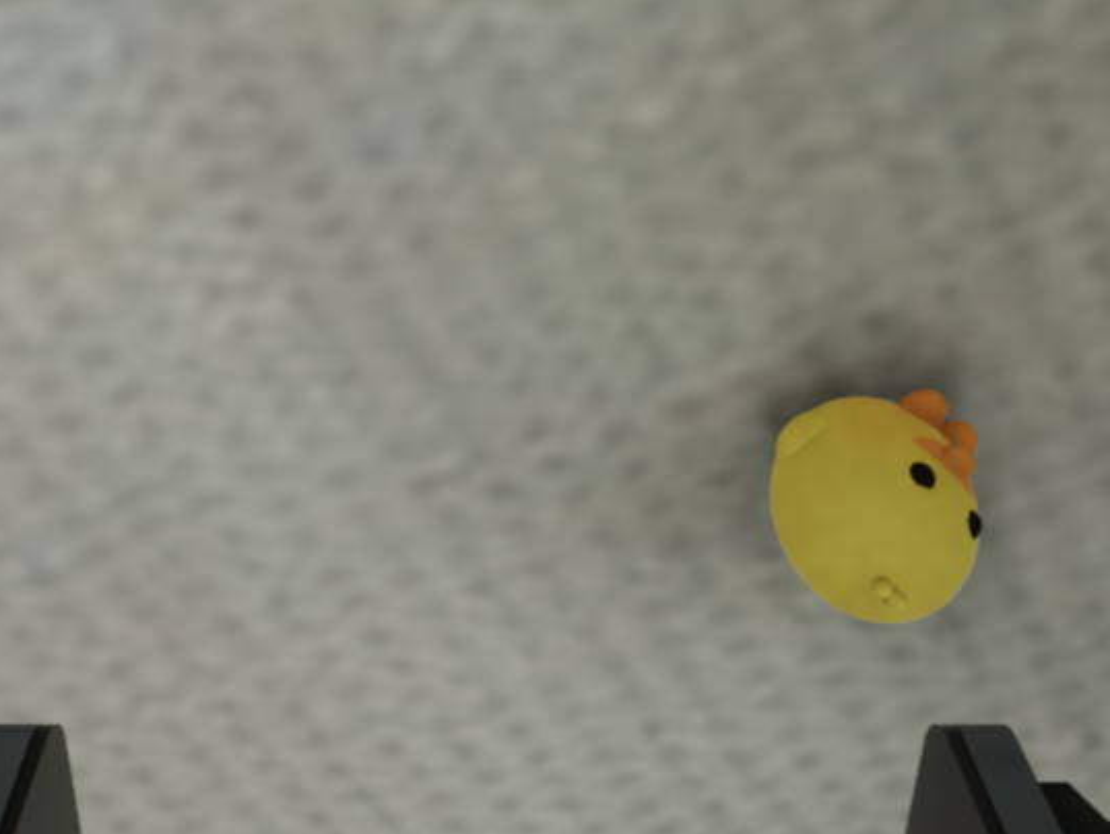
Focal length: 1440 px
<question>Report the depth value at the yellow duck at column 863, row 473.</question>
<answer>Roughly 8.4 in from the viewpoint.</answer>
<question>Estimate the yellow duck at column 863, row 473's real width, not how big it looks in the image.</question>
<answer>About 1.2 in.</answer>
